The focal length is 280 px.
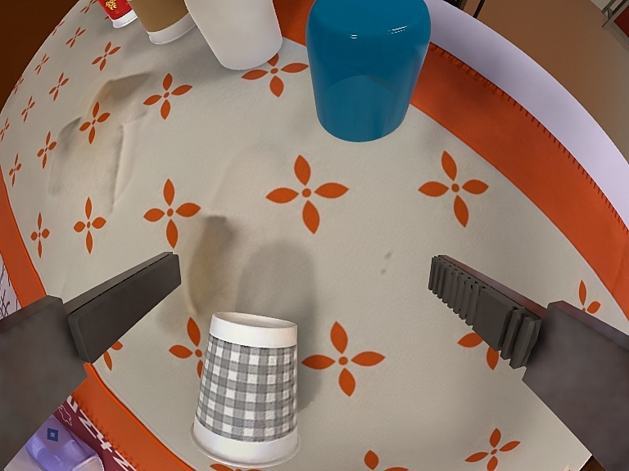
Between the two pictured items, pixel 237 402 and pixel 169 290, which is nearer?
pixel 169 290

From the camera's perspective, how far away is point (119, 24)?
244 millimetres

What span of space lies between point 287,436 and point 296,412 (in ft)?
0.06

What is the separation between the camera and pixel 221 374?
134 millimetres

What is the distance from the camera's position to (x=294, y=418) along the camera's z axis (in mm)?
147

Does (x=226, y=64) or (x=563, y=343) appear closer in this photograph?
(x=563, y=343)

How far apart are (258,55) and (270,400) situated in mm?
255

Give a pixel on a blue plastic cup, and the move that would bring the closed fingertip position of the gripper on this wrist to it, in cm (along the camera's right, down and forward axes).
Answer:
(364, 71), offset (2.7, -9.2, 2.1)

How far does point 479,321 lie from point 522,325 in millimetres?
17

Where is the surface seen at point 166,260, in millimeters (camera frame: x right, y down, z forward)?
(-49, 8, 84)

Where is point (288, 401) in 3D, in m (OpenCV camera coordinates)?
(-0.015, 0.097, 0.143)

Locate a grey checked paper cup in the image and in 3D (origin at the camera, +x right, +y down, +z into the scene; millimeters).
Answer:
[262, 355], at (-28, 65, 139)

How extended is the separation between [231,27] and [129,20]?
0.26m

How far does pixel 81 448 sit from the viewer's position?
0.18 m

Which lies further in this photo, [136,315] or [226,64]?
[226,64]

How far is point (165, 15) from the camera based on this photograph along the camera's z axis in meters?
0.20

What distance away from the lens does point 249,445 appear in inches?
4.80

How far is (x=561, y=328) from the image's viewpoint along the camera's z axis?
1.44 inches

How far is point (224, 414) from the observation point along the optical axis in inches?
4.97
